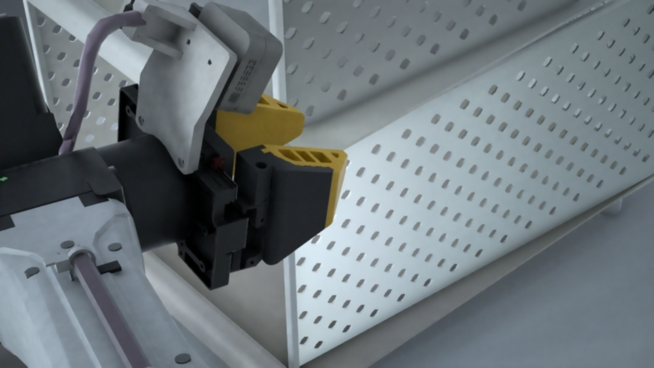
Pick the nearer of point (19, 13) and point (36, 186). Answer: Point (36, 186) is in front.
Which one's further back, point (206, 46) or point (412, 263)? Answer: Probably point (412, 263).
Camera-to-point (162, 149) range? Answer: It's roughly 0.710 metres from the lens.
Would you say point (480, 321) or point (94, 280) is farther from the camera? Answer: Point (480, 321) is farther.
